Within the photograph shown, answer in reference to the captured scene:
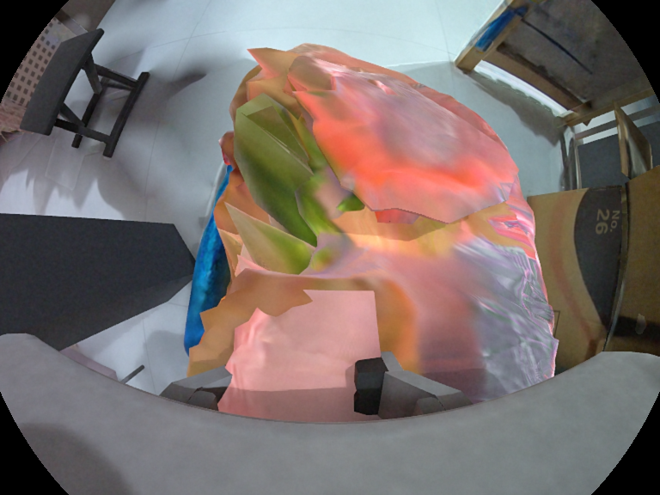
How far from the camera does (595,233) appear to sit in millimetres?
308

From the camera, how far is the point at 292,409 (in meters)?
0.06

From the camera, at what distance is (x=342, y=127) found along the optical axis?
0.306 feet

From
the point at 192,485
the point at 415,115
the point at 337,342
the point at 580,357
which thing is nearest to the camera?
the point at 192,485

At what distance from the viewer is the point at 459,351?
8.7 cm

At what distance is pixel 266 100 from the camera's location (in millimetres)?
102

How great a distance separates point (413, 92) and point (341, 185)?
0.254ft

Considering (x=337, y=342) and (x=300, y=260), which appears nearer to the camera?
(x=337, y=342)

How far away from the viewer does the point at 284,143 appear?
0.12m

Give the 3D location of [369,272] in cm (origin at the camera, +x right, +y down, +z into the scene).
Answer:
(1.6, 1.0, 10.1)

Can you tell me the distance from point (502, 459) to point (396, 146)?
0.10 metres

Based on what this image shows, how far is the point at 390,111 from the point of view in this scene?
0.10 metres

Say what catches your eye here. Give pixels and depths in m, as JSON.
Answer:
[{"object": "black folding stool", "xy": [108, 75], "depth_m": 0.390}]

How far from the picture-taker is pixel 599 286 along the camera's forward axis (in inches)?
11.21

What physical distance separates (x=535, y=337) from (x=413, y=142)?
11.7cm

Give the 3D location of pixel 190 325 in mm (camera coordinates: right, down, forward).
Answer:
(-201, 112, 307)

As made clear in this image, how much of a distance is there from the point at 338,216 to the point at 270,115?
0.06m
